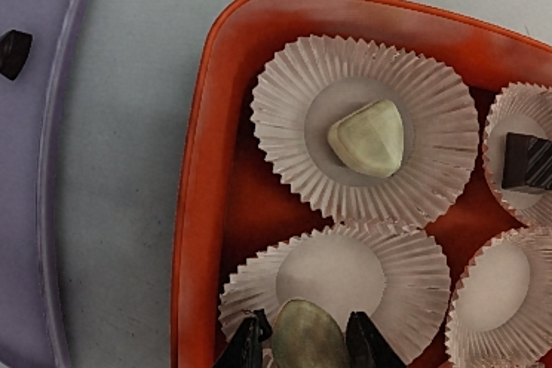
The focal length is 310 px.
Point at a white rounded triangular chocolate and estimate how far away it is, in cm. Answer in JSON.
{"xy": [379, 131], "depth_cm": 10.8}
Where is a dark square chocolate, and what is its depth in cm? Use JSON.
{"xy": [521, 169], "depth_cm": 11.3}
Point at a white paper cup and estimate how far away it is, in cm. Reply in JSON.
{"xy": [517, 313], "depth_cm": 12.1}
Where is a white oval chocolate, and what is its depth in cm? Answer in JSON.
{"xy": [321, 339], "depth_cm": 8.3}
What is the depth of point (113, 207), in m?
0.132
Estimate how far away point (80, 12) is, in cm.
13.3
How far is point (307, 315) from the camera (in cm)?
8.8
